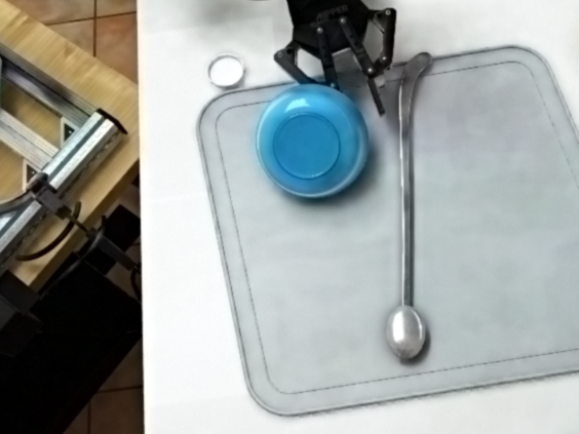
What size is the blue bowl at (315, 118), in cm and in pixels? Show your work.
Physical size ~ 11.4 cm
Opposite edges: (312, 84), (312, 198)
Size in the image = 198 - 84 = 114 px
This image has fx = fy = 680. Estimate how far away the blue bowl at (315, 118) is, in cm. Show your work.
Depth = focal length * physical size / size in the image = 680 * 11.4 / 114 = 68.0 cm
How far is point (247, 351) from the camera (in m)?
0.668
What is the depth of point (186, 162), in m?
0.746
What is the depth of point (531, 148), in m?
0.721
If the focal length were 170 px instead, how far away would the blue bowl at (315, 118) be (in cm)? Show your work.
Depth = focal length * physical size / size in the image = 170 * 11.4 / 114 = 17.0 cm
